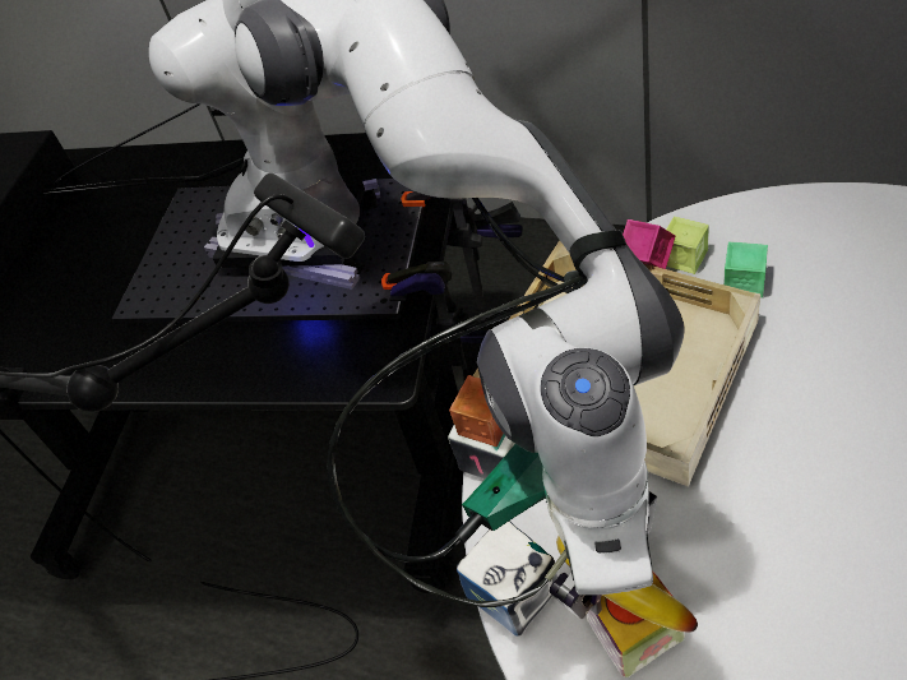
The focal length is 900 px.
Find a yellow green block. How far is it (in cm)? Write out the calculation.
Pixel: (686, 239)
Endpoints: (679, 270), (691, 220)
Span in the image = √((691 − 679)² + (270 − 220)²) = 51 px
True span ≈ 7.4 cm
Depth = focal length × true span ÷ span in the image = 900 × 7.4 ÷ 51 = 130.6 cm
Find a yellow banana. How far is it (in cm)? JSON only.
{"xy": [639, 605], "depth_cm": 89.0}
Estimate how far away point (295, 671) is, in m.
1.756
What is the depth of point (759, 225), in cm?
137.0
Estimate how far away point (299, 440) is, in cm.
212.4
